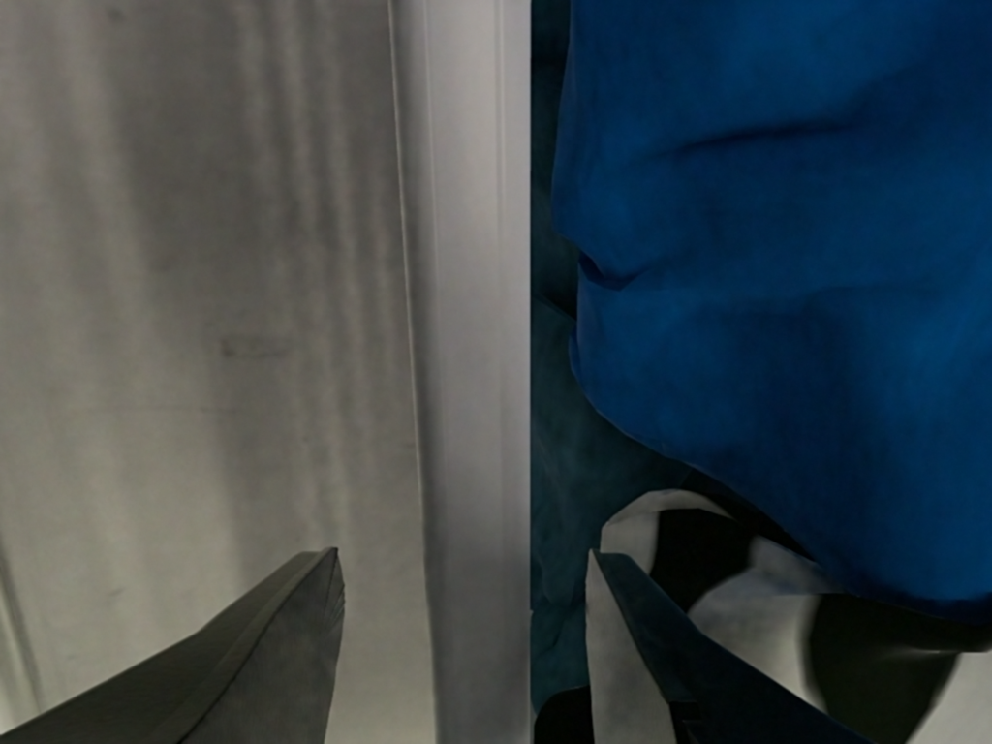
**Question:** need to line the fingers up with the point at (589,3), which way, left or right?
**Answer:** right

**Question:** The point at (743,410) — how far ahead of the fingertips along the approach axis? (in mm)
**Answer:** 12 mm

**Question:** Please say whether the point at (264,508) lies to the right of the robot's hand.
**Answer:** no

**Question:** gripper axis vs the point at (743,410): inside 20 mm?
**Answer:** no

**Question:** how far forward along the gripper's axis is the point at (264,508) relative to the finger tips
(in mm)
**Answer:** 59 mm

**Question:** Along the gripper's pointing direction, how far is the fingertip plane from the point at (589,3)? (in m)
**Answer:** 0.031 m

